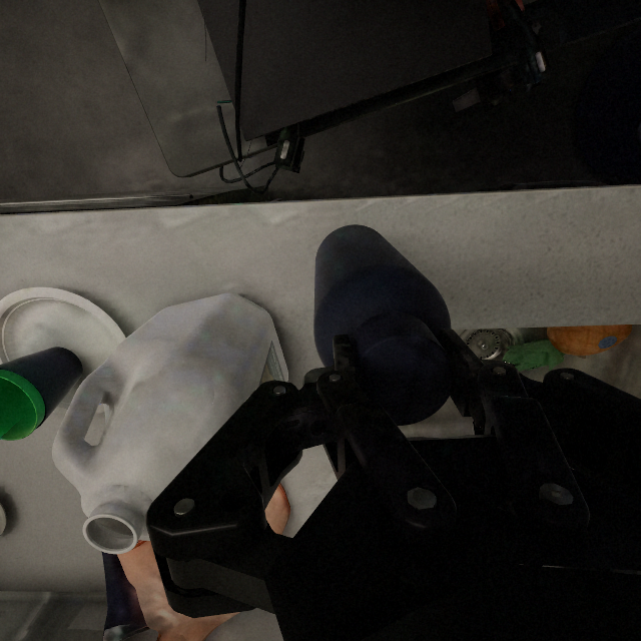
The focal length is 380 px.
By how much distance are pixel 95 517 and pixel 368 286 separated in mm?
211

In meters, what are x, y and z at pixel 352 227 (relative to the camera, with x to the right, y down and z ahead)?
(0.027, -0.079, 0.321)

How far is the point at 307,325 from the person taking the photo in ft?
1.449

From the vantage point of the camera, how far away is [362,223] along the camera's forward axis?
0.397 metres

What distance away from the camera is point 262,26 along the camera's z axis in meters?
0.371

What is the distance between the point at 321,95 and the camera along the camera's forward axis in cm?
39.1

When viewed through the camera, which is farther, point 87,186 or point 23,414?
point 87,186

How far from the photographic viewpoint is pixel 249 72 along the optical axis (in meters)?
0.386

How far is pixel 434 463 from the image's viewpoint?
9.0 cm

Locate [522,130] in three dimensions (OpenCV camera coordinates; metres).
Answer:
(0.608, -0.572, 1.134)

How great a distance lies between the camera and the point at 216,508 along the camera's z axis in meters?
0.077

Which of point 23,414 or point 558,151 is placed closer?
point 23,414

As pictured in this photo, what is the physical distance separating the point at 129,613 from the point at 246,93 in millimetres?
671

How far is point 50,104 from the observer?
1153 millimetres

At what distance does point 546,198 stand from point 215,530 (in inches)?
16.92

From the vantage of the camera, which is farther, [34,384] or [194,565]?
[34,384]

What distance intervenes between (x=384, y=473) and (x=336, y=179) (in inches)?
48.19

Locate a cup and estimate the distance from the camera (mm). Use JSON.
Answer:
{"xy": [63, 371], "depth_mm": 430}
